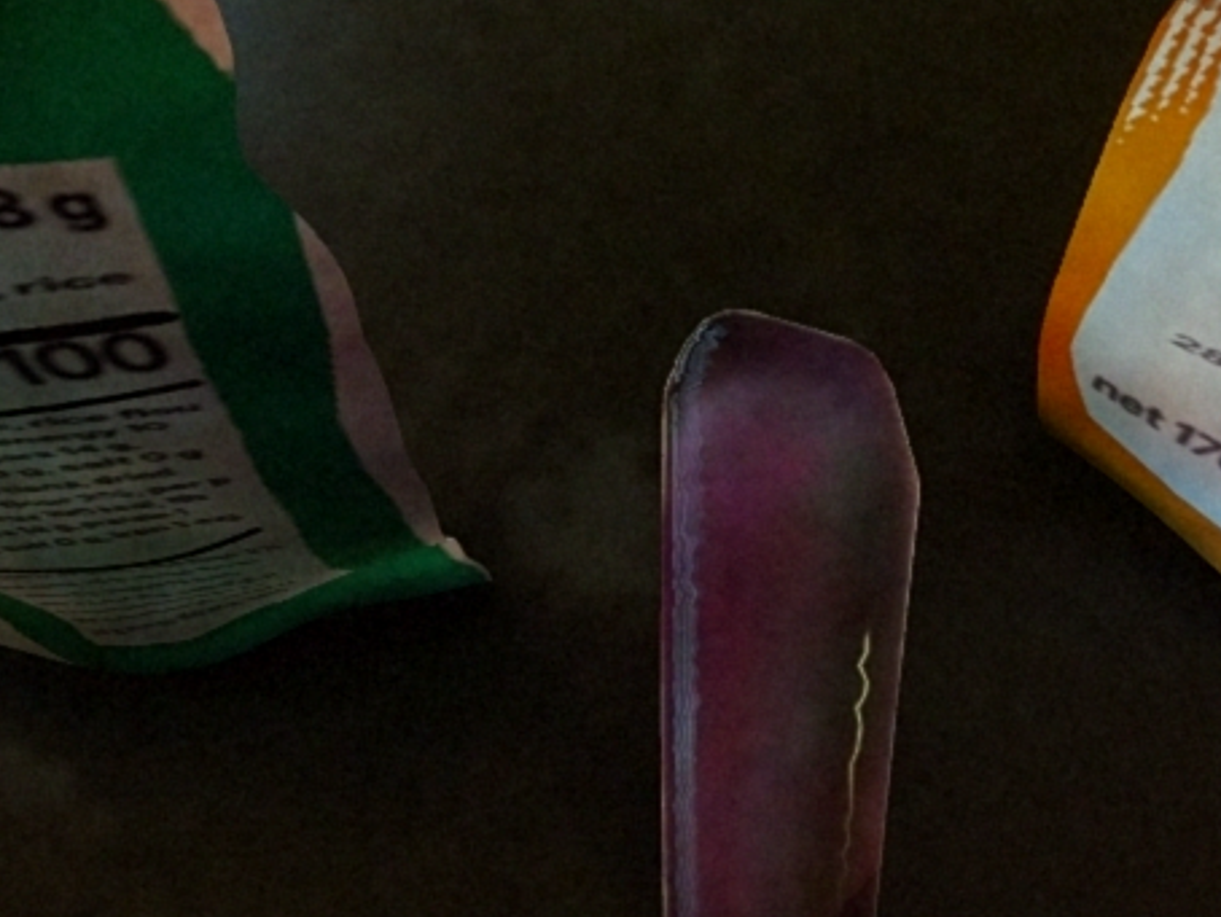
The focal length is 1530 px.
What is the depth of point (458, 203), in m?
0.263
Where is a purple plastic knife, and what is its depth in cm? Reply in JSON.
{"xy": [810, 447], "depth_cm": 13.8}
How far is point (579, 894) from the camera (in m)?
0.228
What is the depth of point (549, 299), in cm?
25.8
